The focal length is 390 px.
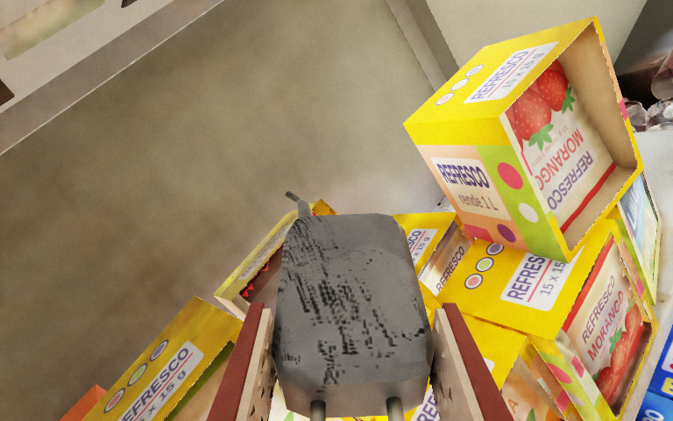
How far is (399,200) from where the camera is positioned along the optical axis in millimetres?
549

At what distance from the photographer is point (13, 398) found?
0.33m

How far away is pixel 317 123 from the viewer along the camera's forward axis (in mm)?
472

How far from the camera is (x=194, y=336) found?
20.9 cm

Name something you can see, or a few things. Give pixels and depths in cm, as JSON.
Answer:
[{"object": "dark grey plug charger", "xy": [342, 294], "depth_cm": 10.6}]

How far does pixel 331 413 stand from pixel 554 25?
84.7 cm

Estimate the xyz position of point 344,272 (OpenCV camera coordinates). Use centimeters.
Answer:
(0.2, 1.8, 11.2)

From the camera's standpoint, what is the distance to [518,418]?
0.825ft

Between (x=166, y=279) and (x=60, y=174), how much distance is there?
5.28 inches

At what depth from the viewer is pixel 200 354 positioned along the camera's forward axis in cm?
18.9

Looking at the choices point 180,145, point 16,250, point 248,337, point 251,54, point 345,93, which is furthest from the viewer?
point 345,93

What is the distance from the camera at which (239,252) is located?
0.43m

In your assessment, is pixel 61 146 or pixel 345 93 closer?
pixel 61 146

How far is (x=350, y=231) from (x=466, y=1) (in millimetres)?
606

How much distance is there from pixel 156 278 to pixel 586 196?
0.38 meters

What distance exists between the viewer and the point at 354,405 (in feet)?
0.32

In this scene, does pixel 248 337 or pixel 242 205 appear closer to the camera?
pixel 248 337

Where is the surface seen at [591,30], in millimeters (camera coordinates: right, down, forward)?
(149, -105, 226)
